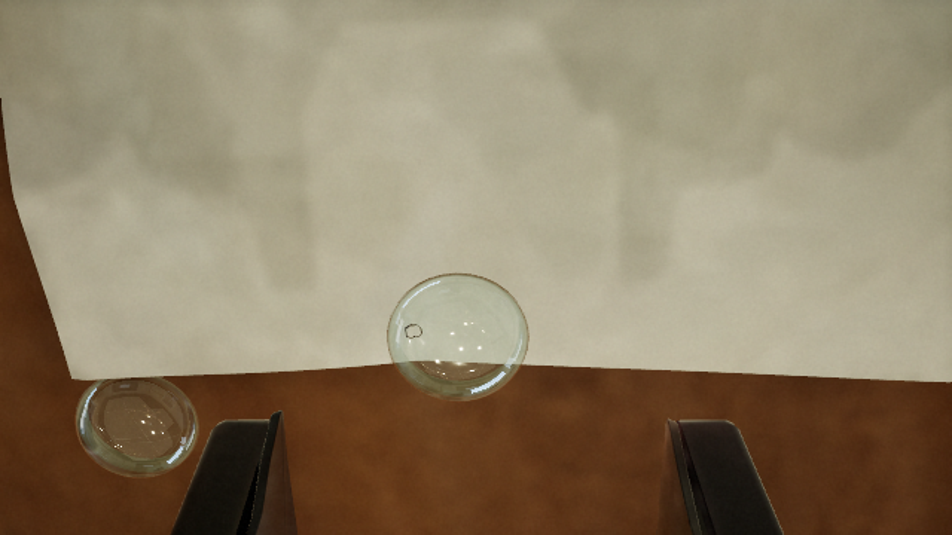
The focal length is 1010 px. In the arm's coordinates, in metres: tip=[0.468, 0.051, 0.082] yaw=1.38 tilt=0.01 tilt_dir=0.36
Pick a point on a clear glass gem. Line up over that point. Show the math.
Clear glass gem: pixel (485, 338)
Spot straight below the gripper: (473, 351)
Gap right in the picture ≈ 0.002 m
Gap up in the picture ≈ 0.002 m
Picture right, in the arm's axes = (cos(yaw), sin(yaw)) = (cos(1.38), sin(1.38)) = (0.190, 0.982)
Picture up, in the arm's axes = (-sin(yaw), cos(yaw)) = (-0.982, 0.190)
Move = gap right × picture right + gap up × picture up = 0.002 × (0.190, 0.982) + 0.002 × (-0.982, 0.190) = (-0.002, 0.002) m
Goal = tip + move = (0.468, 0.051) + (-0.002, 0.002) = (0.466, 0.053) m
Length of the move = √((-0.002)² + 0.002²) = 0.003 m
Lined up before moving (within 0.02 m)? 0.003 < 0.02, so yes
